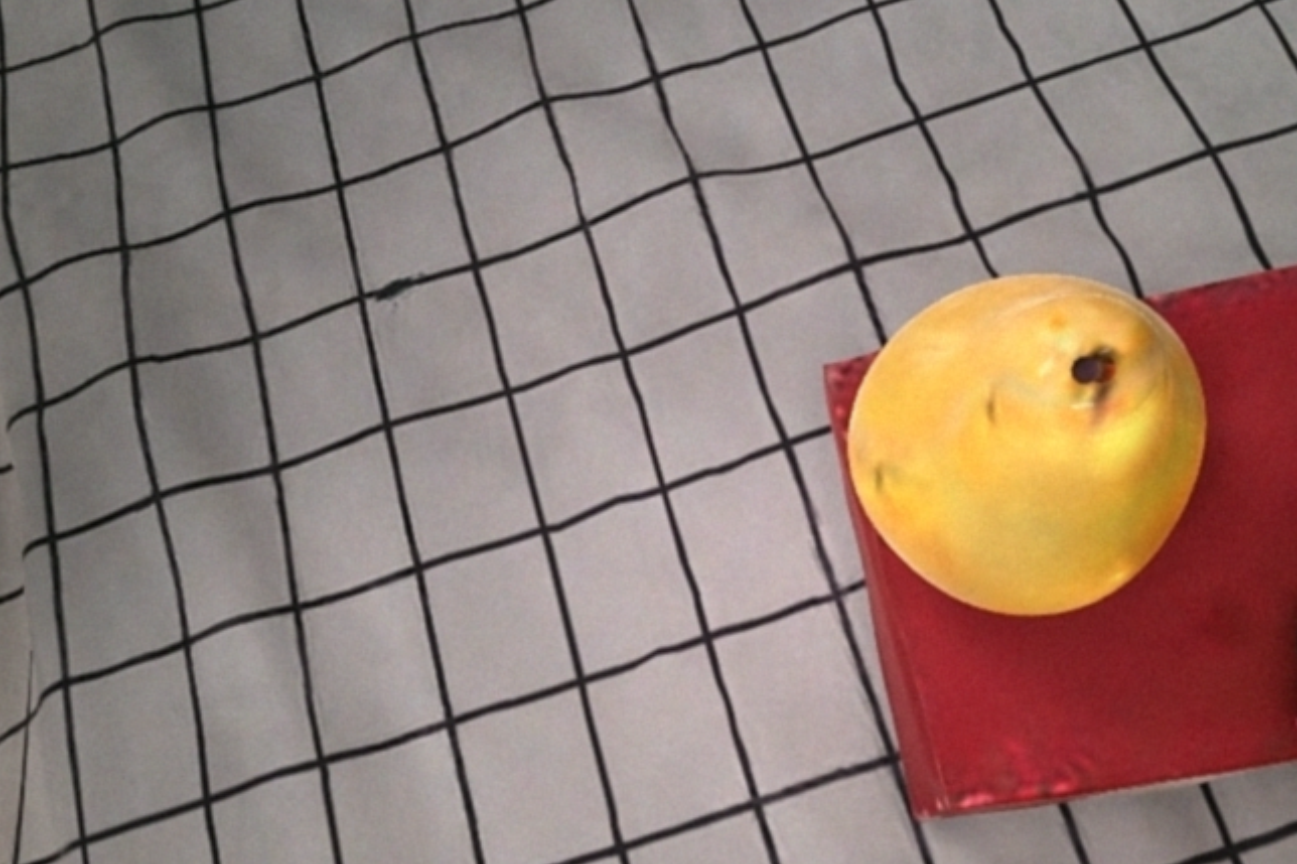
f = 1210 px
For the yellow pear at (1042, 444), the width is 2.7 inches.
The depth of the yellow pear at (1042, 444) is 8.3 inches.
